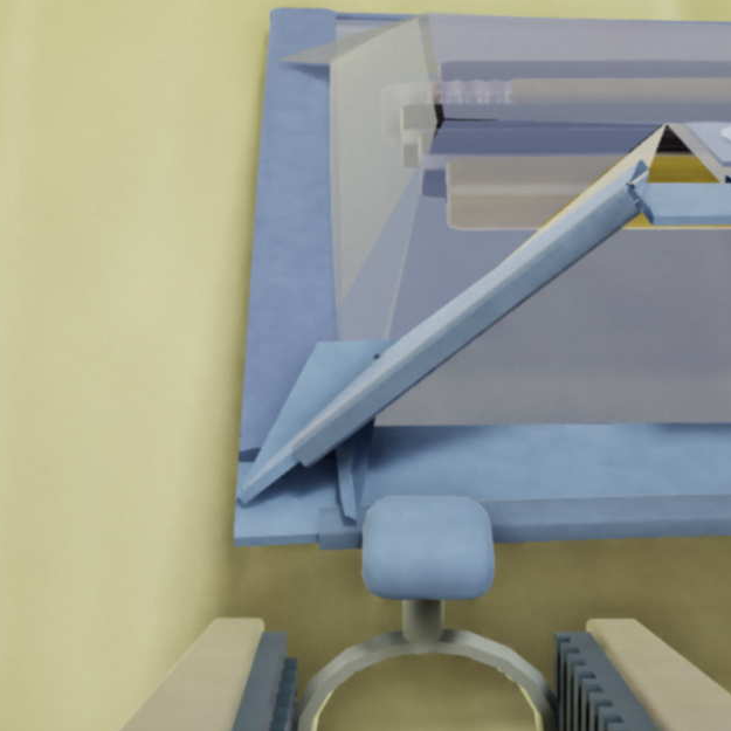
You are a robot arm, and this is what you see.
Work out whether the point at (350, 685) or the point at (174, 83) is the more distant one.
the point at (174, 83)

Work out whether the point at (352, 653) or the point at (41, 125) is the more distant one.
the point at (41, 125)

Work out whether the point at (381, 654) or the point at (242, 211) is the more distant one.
the point at (242, 211)

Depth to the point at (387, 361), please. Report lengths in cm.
Its depth is about 12.5 cm.

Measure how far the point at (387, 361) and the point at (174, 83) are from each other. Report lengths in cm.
It comes to 10.4 cm.

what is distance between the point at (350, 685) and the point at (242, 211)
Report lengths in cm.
Looks like 6.8 cm.

